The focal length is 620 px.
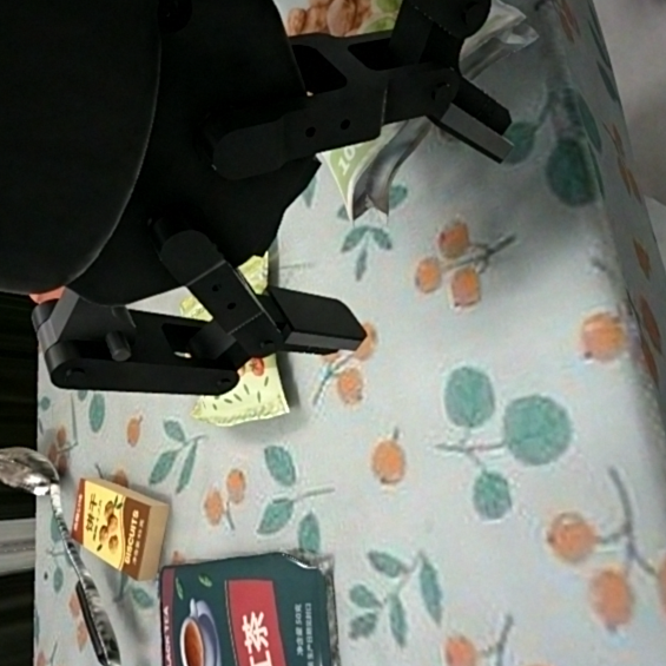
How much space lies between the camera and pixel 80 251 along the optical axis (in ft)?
0.36

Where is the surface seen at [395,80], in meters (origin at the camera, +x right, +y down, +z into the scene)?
(0.015, -0.060, 0.148)

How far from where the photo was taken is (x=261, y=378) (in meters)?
0.40

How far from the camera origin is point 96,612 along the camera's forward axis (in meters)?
0.48

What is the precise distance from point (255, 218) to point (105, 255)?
37 millimetres

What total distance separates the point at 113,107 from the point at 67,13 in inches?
0.55

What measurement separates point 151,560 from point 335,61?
0.42 metres

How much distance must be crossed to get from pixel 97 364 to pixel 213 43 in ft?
0.29

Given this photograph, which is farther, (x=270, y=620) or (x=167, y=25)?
(x=270, y=620)

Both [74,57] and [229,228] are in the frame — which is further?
[229,228]

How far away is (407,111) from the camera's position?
156 mm

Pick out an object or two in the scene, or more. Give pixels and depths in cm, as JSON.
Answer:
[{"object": "silver ladle", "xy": [7, 463], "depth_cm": 61.5}]

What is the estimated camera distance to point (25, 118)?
0.09 m

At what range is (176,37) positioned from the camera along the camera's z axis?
118 mm

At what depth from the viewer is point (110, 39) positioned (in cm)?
9.8

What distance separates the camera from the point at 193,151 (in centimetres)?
13.7

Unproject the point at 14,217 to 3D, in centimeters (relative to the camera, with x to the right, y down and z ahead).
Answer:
(-5.1, -1.8, 10.0)

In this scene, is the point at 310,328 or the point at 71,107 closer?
the point at 71,107
